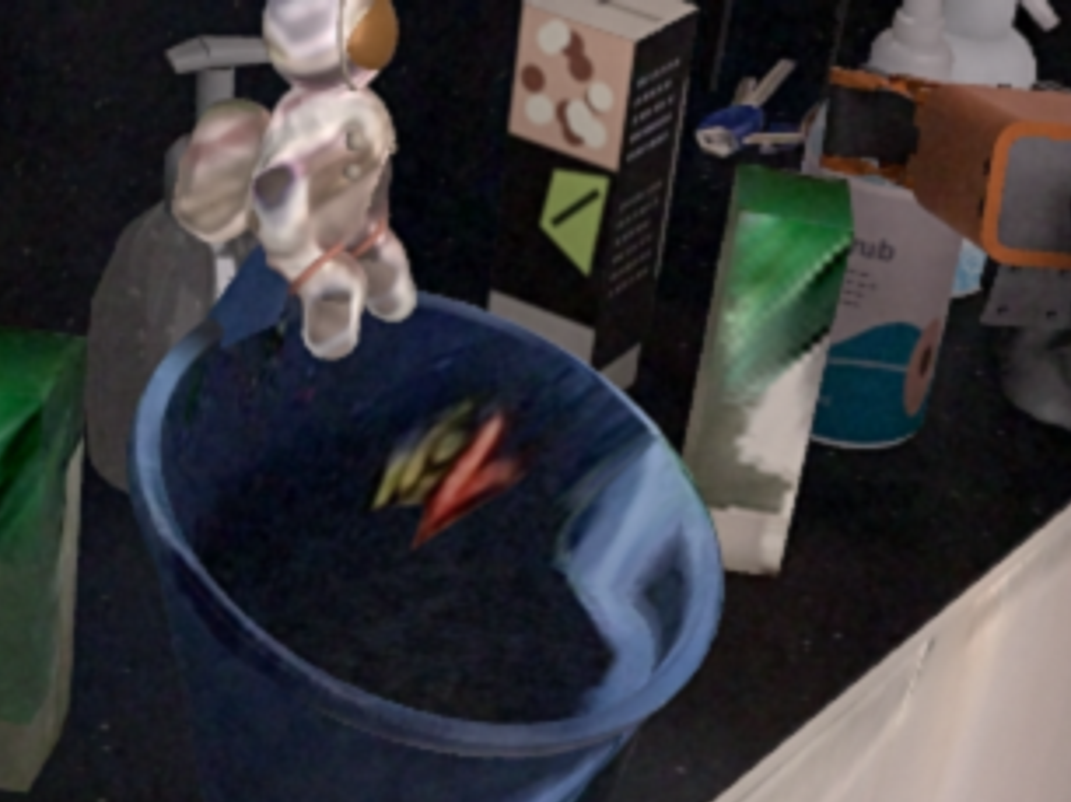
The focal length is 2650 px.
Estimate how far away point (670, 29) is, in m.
0.944
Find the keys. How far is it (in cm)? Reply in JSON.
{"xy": [736, 127], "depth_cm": 124.3}
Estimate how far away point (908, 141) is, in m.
0.851
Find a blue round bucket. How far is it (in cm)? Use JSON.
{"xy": [313, 520], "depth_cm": 80.4}
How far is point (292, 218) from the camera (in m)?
0.708
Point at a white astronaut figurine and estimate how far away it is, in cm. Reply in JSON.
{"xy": [323, 173], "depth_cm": 70.9}
